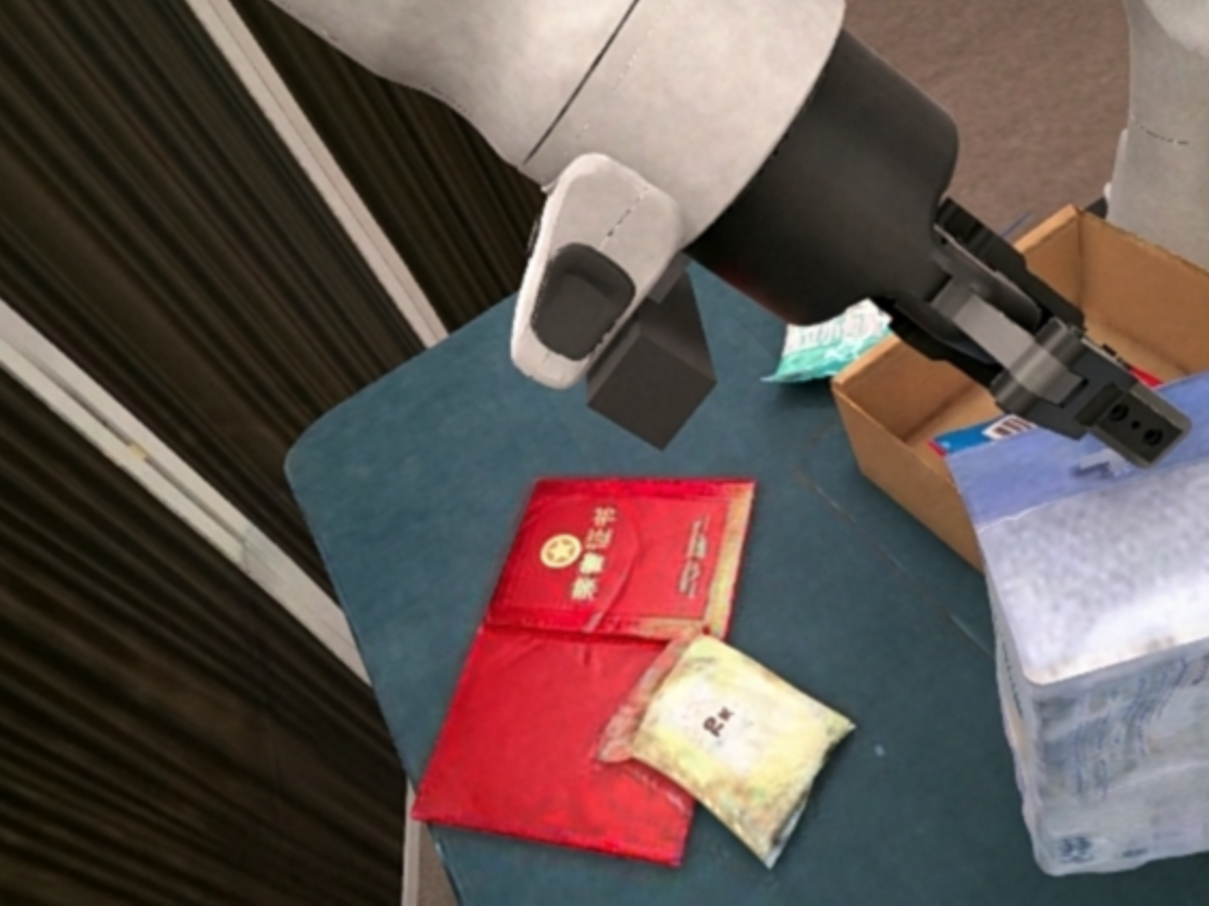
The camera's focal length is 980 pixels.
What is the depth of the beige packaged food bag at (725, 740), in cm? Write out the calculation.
Actual size: about 15.1 cm
Edge pixels: (636, 683), (808, 794)
Size in pixels = sqrt((808 - 636)^2 + (794 - 683)^2) = 205 px
Distance from the camera = focal length * actual size / size in pixels = 980 * 15.1 / 205 = 72.2 cm
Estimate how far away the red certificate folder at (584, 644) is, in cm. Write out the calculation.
Actual size: about 31.1 cm
Edge pixels: (545, 843), (618, 479)
Size in pixels = sqrt((618 - 545)^2 + (843 - 479)^2) = 371 px
Distance from the camera = focal length * actual size / size in pixels = 980 * 31.1 / 371 = 82.2 cm
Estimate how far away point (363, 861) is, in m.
1.329
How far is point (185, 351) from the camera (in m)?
1.223
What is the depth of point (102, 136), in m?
1.138
